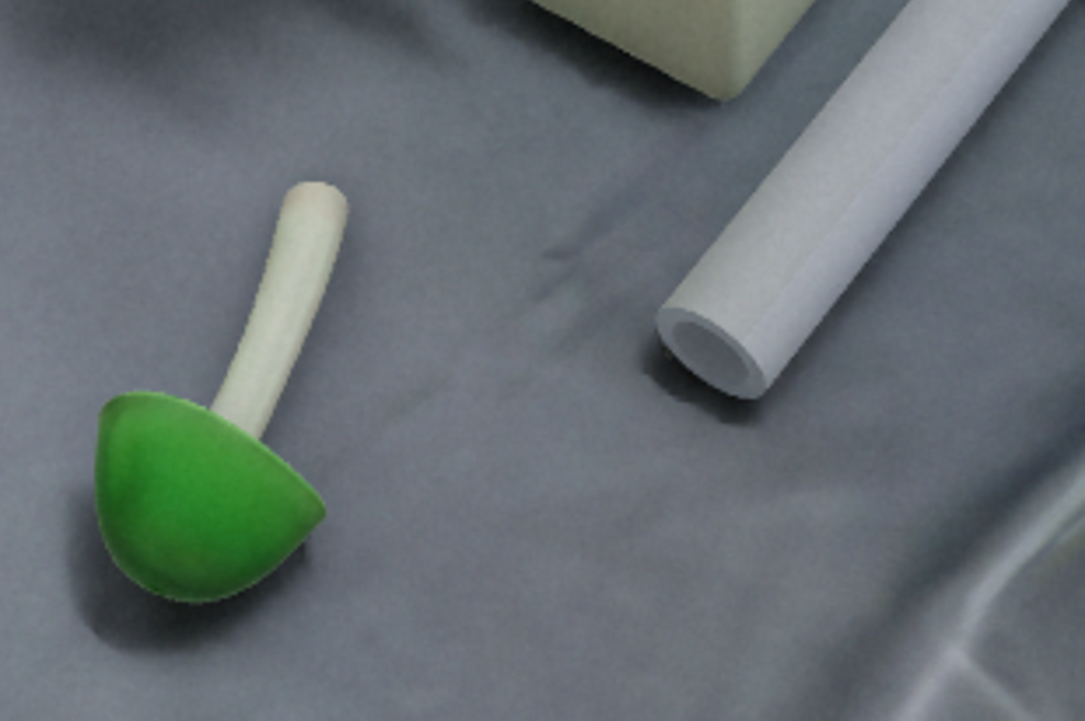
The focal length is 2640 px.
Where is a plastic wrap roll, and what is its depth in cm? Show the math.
Location: (967, 1)
Edges: (861, 61), (958, 139)
Size in the image = √((958 - 861)² + (139 - 61)²) = 124 px
Real size ≈ 3.9 cm
Depth = focal length · real size / size in the image = 2640 · 3.9 / 124 = 83.0 cm
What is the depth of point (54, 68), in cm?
93.3
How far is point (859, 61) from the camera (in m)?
0.880
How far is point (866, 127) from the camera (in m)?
0.817
